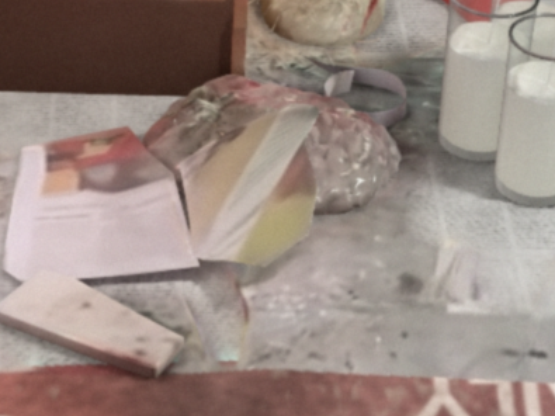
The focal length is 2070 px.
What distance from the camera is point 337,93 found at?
1989 millimetres

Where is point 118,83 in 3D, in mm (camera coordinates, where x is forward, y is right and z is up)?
(1962, -151, 118)

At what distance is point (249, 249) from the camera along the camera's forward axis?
1702 mm

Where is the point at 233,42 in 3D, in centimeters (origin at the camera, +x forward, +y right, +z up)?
(193.2, -4.1, 15.4)

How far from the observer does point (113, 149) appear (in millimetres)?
1864

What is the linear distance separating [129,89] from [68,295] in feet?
1.129

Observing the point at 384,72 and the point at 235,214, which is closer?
the point at 235,214

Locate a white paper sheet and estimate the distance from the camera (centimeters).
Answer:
(100, 224), 177.9 centimeters

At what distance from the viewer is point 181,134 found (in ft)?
6.101

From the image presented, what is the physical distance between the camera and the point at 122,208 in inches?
70.69

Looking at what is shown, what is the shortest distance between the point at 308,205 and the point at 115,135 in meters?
0.250

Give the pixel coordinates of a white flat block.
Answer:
[73, 314]

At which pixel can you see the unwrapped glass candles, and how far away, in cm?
[538,72], 176.6 cm

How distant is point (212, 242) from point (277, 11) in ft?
1.375

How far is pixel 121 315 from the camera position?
1.659 metres

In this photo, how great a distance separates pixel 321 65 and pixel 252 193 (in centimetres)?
28.4

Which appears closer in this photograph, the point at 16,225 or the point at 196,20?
the point at 16,225

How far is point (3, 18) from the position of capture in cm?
192.0

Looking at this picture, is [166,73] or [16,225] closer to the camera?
[16,225]

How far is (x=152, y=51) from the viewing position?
194.3cm
